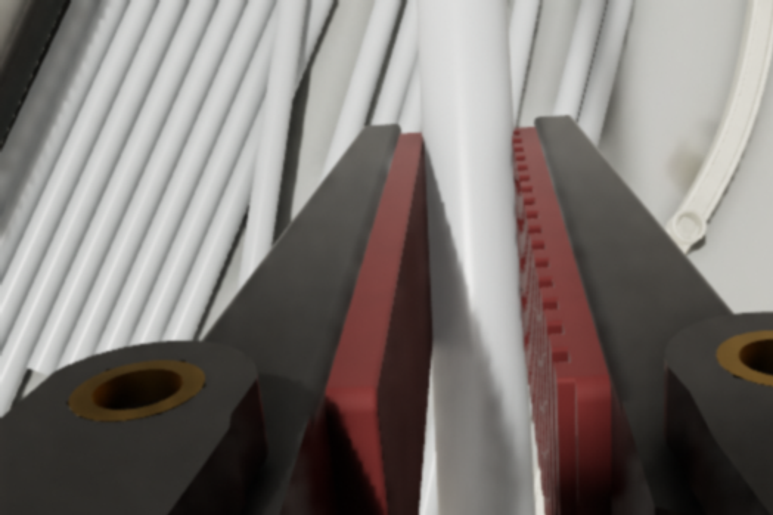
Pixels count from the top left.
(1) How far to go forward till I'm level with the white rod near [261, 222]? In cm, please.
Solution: 26.7 cm
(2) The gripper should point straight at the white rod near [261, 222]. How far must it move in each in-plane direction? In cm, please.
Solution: 8.4 cm left / 8.4 cm down
